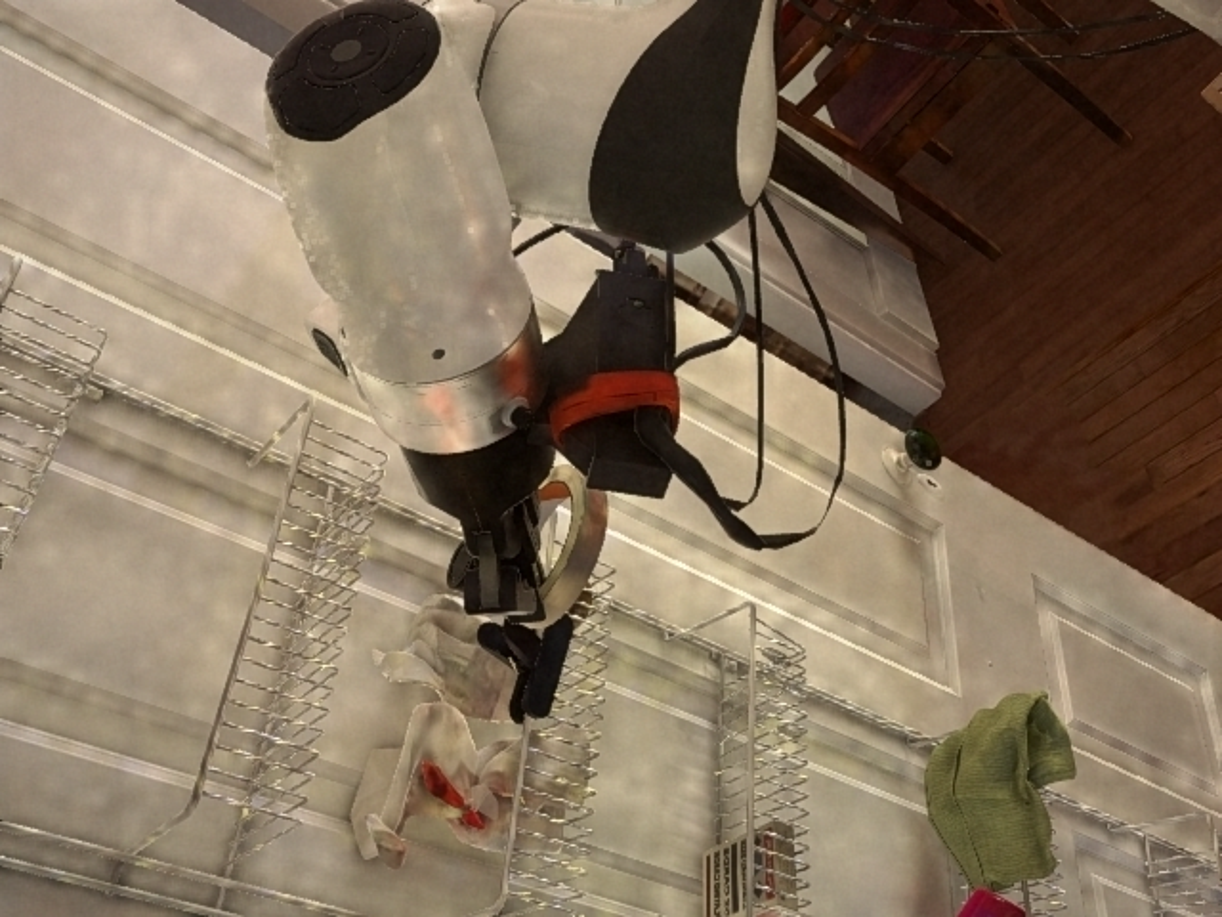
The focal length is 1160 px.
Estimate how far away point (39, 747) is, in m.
0.687
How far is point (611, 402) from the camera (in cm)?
52.5
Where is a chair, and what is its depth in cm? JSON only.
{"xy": [842, 65], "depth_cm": 232.0}
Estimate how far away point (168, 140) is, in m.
0.952
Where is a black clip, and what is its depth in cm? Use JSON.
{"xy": [539, 692], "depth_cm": 76.2}
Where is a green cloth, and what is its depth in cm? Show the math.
Pixel: (980, 822)
Endpoints: (979, 710), (1028, 880)
Span in pixels = √((1028 − 979)² + (880 − 710)²) = 177 px
Physical span ≈ 14.6 cm
Depth = focal length × physical span / span in pixels = 1160 × 14.6 / 177 = 95.7 cm
